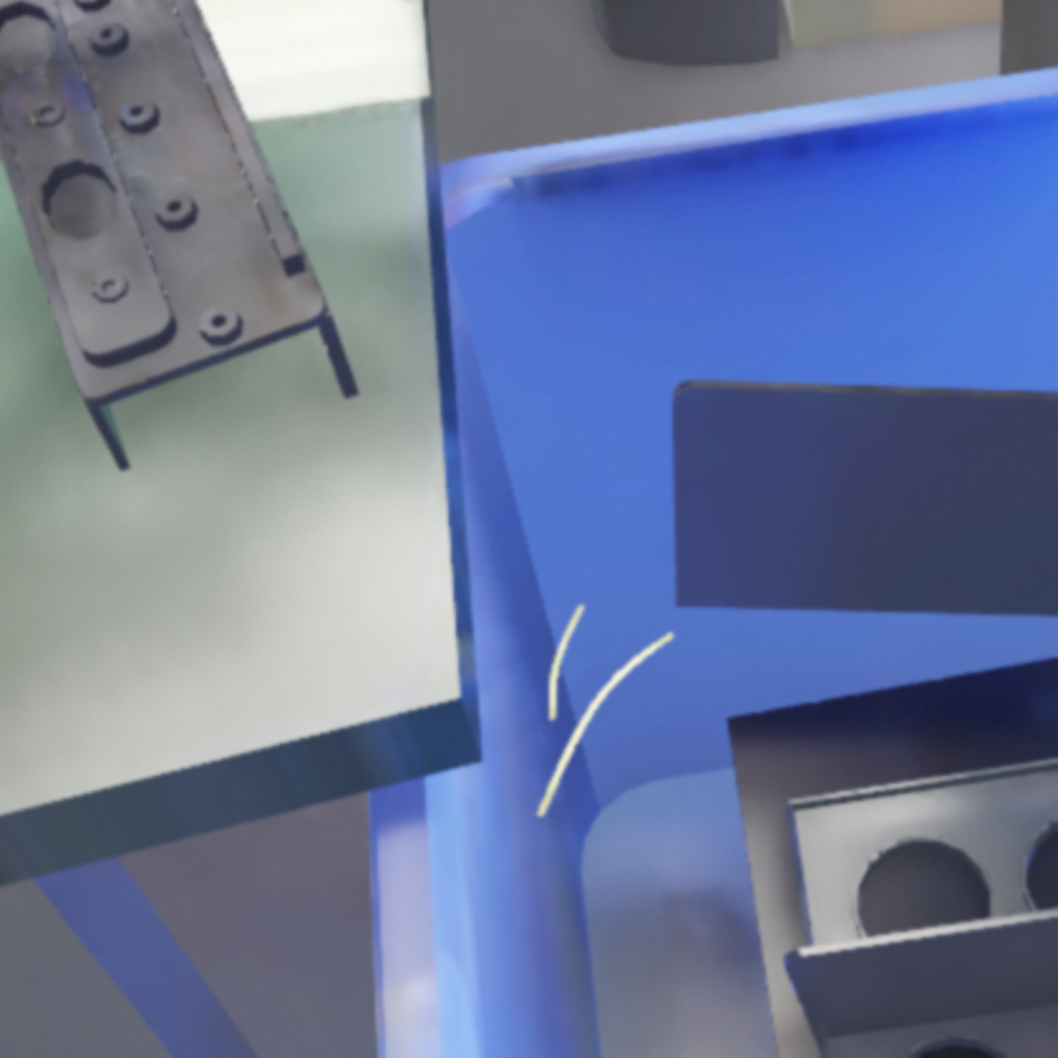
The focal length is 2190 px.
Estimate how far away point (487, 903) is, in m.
0.49
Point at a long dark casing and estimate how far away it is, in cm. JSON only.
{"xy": [157, 205], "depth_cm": 42.8}
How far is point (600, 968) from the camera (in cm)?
72.6
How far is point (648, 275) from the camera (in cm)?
58.5
